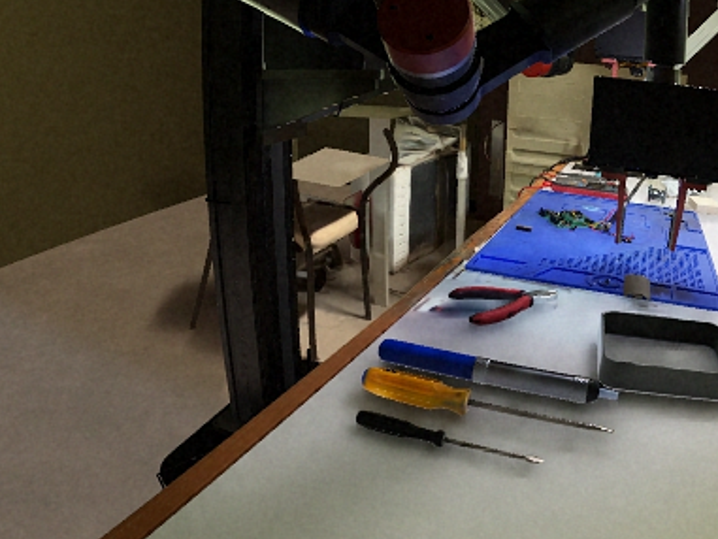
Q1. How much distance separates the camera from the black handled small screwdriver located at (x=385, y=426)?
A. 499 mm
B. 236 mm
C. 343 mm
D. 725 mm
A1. C

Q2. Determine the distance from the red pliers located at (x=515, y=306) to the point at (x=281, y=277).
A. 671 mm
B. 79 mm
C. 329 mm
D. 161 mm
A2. A

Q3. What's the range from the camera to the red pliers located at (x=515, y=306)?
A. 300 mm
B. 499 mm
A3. B

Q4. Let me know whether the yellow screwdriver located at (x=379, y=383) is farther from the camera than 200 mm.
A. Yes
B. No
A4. A

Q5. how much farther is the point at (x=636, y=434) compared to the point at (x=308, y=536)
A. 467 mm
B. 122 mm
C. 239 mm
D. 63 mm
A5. D

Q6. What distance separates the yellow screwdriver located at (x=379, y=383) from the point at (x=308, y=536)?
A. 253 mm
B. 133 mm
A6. B

